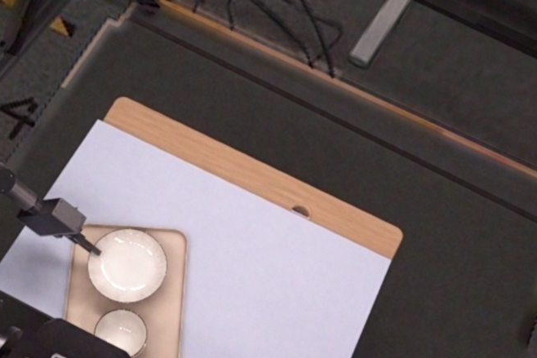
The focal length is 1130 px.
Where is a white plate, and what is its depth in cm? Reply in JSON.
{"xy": [141, 271], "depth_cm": 258.6}
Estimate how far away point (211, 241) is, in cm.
266.2
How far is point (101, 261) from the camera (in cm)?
258.3
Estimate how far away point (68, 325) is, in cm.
184.1
